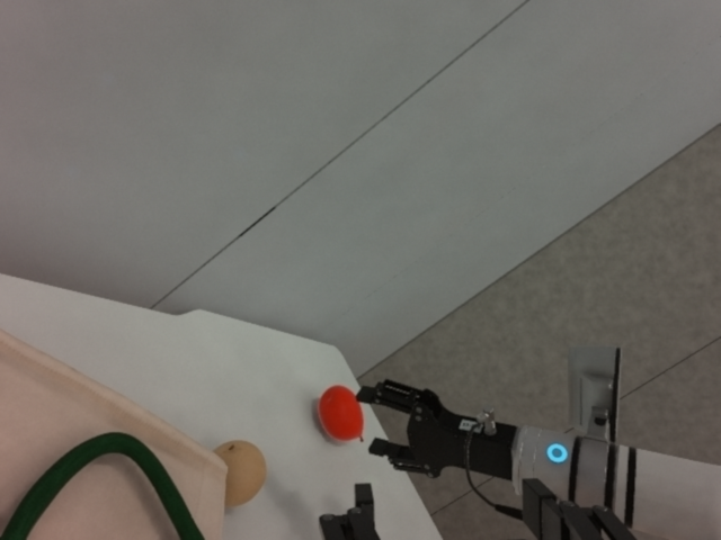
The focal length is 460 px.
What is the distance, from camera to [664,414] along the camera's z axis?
106.8 centimetres

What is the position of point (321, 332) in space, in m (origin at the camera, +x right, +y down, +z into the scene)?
(-0.078, 0.126, 0.937)

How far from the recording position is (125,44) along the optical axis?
331mm

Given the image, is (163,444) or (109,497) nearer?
(109,497)

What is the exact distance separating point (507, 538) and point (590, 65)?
41.53 inches

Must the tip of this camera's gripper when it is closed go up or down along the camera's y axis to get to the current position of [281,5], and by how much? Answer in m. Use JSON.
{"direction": "up", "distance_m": 0.301}

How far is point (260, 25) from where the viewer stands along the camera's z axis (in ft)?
1.205

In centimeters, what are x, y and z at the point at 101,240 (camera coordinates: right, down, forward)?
(-25.5, -2.9, 45.8)

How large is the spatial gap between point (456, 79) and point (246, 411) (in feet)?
1.521

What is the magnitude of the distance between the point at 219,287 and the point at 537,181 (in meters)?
0.608

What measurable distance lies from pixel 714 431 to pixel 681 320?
25.0 centimetres

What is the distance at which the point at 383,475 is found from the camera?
0.782 m

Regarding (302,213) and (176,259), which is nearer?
(176,259)

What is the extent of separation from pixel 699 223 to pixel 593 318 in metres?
0.311

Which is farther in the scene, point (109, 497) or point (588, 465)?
point (588, 465)

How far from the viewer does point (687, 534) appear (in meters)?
0.314

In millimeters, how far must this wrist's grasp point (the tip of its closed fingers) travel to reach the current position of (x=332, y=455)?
529

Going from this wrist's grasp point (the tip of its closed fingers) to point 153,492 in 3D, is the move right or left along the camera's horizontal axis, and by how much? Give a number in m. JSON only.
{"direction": "left", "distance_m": 0.176}

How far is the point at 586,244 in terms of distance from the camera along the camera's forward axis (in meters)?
1.090

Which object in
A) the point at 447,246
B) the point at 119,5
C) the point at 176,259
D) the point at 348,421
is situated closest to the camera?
the point at 119,5

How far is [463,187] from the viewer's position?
0.746 m

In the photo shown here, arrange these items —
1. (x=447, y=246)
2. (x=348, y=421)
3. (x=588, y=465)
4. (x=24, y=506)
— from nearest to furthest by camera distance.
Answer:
1. (x=24, y=506)
2. (x=588, y=465)
3. (x=348, y=421)
4. (x=447, y=246)

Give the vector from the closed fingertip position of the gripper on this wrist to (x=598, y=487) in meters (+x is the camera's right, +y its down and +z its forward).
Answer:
(0.139, 0.065, 0.152)

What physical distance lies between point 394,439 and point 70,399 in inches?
39.31

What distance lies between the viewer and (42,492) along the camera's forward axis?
239mm

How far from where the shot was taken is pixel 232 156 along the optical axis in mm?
456

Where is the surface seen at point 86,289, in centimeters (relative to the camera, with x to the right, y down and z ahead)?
(-29.5, 2.1, 50.1)
